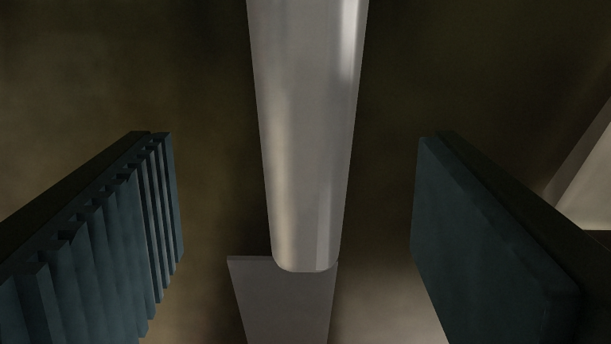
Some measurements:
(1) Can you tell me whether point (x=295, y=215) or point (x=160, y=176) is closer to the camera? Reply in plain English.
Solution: From the camera's viewpoint, the closer of point (x=295, y=215) and point (x=160, y=176) is point (x=160, y=176).
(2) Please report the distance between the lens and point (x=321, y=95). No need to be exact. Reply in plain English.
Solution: Along the camera's viewing axis, point (x=321, y=95) is 8 cm out.
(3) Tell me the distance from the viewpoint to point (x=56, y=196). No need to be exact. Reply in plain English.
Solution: Point (x=56, y=196) sits 6 cm from the camera.
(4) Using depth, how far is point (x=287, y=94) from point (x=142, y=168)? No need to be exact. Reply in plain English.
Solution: Point (x=287, y=94) and point (x=142, y=168) sit about 3 cm from each other.
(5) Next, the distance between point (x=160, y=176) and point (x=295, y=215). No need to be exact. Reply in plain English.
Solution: Point (x=295, y=215) lies at a distance from point (x=160, y=176) of about 4 cm.
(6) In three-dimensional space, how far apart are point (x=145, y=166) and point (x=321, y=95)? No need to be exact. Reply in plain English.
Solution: Taking depth into account, point (x=145, y=166) and point (x=321, y=95) are 3 cm apart.
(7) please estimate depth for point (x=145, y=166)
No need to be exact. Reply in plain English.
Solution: Point (x=145, y=166) sits 7 cm from the camera.
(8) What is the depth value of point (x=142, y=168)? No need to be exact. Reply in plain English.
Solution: Point (x=142, y=168) sits 7 cm from the camera.
